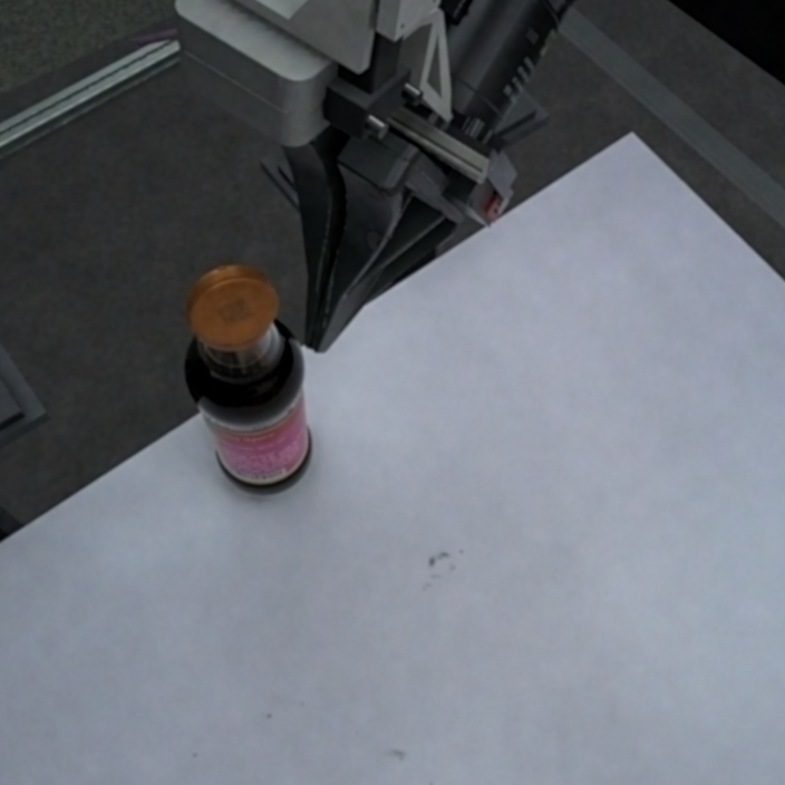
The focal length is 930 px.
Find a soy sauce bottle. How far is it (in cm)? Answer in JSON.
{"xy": [239, 310], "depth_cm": 41.7}
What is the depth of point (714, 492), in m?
0.677
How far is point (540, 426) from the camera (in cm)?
68.3
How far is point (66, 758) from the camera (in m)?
0.561
